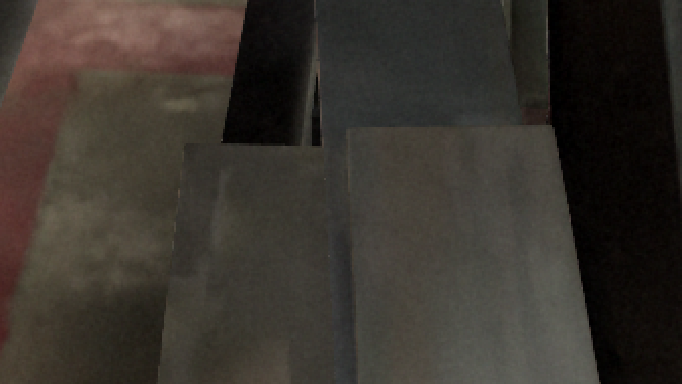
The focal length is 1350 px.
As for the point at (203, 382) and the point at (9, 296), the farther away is the point at (9, 296).
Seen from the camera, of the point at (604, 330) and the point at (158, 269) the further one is the point at (158, 269).
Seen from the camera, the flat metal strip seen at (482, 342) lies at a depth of 27.5 centimeters.
